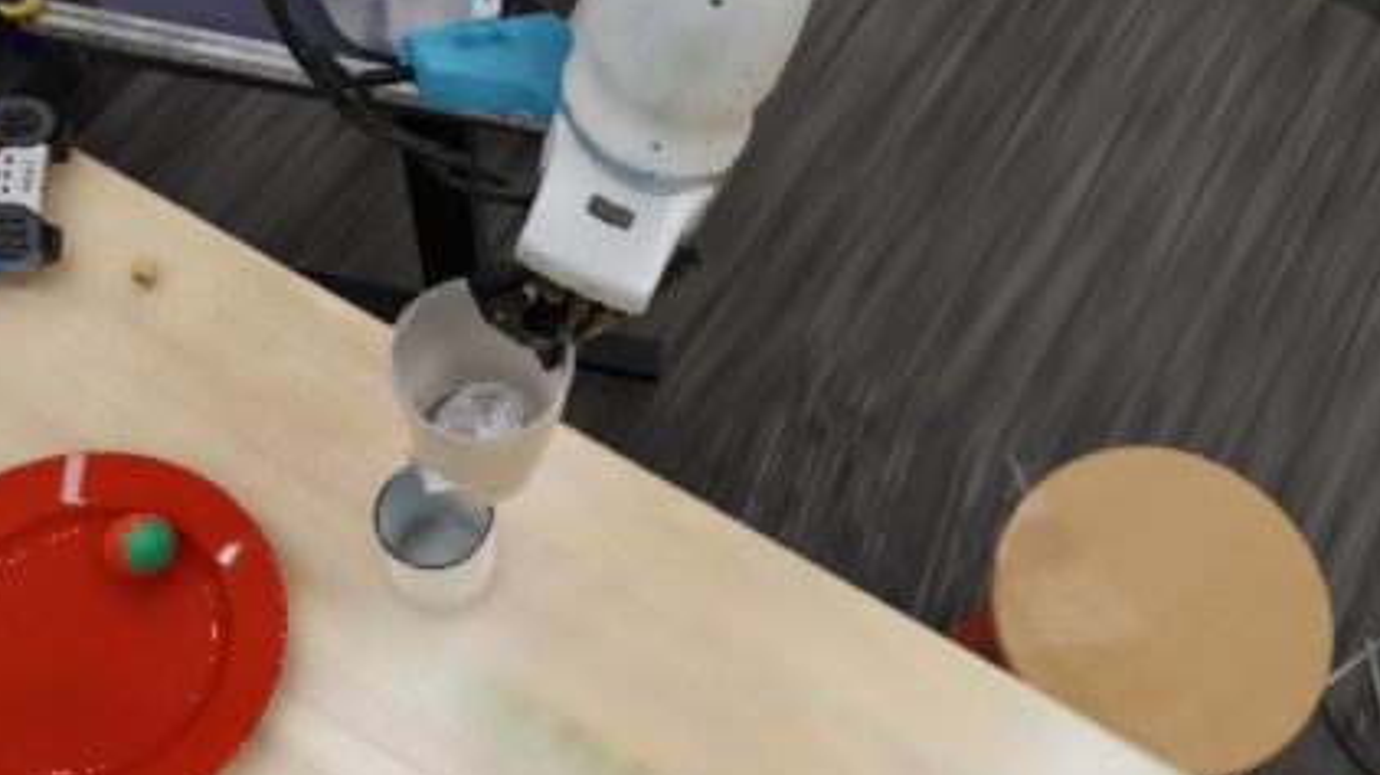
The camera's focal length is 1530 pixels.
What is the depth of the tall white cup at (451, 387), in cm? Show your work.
True size ~ 9.9 cm
Endpoints: (386, 366), (558, 423)
Apparent size = sqrt((558 - 386)**2 + (423 - 366)**2) = 181 px
Depth = focal length * true size / apparent size = 1530 * 9.9 / 181 = 83.7 cm
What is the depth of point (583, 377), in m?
2.24
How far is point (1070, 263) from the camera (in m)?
2.43
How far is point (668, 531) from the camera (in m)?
1.08
